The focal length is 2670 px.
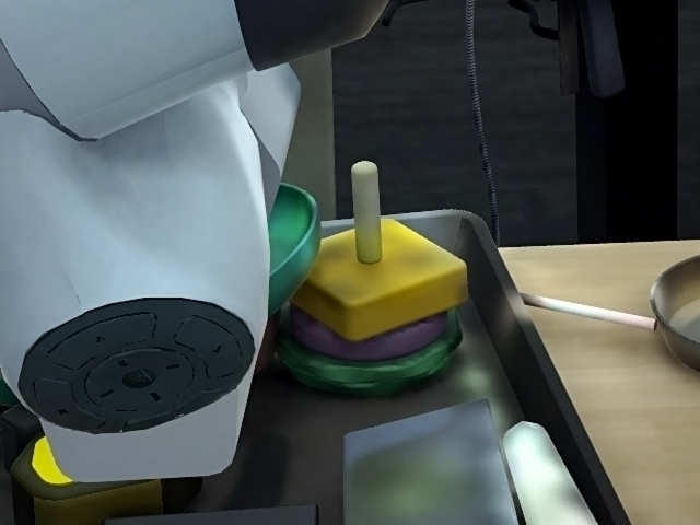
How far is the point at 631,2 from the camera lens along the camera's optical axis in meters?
2.04

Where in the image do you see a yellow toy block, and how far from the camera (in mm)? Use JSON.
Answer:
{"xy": [369, 286], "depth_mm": 1208}

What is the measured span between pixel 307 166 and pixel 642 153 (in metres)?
0.35

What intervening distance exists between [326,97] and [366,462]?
0.75m

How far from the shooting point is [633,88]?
6.800 ft

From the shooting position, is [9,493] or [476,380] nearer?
[9,493]

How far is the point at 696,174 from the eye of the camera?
3.04 m

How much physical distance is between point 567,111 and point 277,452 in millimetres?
2060

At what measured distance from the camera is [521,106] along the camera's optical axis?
3223mm

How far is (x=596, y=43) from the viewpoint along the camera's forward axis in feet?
6.21

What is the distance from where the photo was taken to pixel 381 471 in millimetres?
1116

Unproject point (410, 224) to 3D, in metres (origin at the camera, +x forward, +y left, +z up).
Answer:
(1.345, -0.031, 0.019)

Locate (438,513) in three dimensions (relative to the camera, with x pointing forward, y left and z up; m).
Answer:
(1.087, -0.036, -0.102)

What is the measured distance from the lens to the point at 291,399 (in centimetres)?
122.7

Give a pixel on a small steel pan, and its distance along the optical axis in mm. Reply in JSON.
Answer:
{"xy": [681, 303], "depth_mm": 1294}

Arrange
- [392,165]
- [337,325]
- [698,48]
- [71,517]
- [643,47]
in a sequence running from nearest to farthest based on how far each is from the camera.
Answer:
[71,517] < [337,325] < [643,47] < [392,165] < [698,48]

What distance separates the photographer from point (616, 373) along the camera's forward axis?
1.25 m

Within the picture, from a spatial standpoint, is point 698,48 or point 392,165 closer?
point 392,165

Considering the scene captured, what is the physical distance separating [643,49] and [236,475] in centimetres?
96.6
